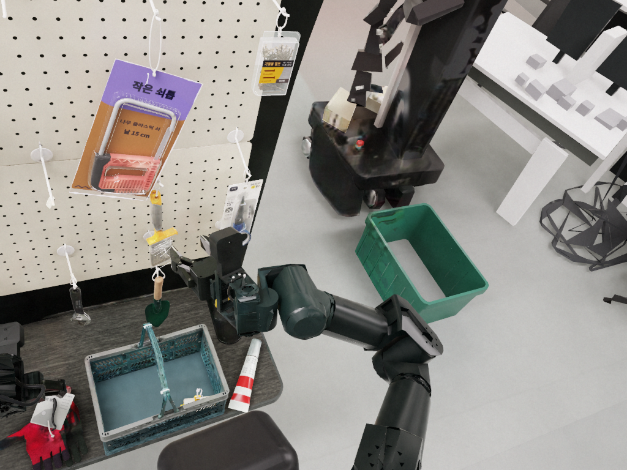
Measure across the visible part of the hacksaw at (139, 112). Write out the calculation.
Physical size ≈ 13.6 cm
Edges: (102, 95), (180, 132)
Apparent size = √((180 - 102)² + (132 - 95)²) = 86 px
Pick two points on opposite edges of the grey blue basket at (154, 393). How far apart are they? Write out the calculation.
Physical size ≈ 24.5 cm
Edges: (138, 342), (171, 432)
Apparent size = √((171 - 138)² + (432 - 342)²) = 96 px
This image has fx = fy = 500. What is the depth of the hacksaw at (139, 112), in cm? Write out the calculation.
Distance = focal length · physical size / apparent size = 500 · 13.6 / 86 = 79.1 cm
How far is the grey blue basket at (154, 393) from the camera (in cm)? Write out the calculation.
Distance = focal length · physical size / apparent size = 500 · 24.5 / 96 = 127.6 cm
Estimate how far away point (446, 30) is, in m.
2.360
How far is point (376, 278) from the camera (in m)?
2.614
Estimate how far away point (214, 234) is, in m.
0.812
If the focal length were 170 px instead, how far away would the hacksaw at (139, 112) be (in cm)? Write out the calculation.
Distance = focal length · physical size / apparent size = 170 · 13.6 / 86 = 26.9 cm
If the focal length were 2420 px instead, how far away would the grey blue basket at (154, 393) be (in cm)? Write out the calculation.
Distance = focal length · physical size / apparent size = 2420 · 24.5 / 96 = 617.6 cm
